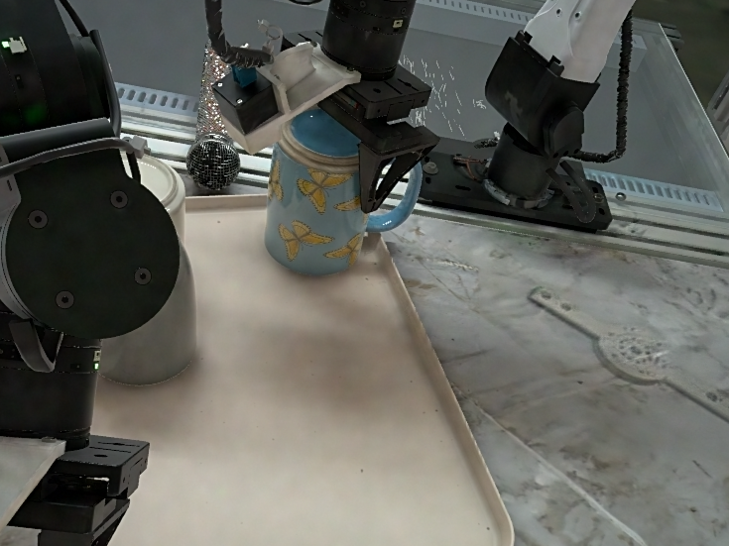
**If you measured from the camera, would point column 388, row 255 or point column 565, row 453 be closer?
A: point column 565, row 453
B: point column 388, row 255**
A: point column 565, row 453

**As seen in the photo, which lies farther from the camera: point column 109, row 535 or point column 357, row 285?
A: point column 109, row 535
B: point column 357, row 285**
B: point column 357, row 285

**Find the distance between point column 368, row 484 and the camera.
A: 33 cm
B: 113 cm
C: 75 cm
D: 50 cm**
D: 50 cm

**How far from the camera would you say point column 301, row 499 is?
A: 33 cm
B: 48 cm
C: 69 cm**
B: 48 cm

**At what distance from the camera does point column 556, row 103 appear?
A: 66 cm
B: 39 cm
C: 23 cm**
A: 66 cm

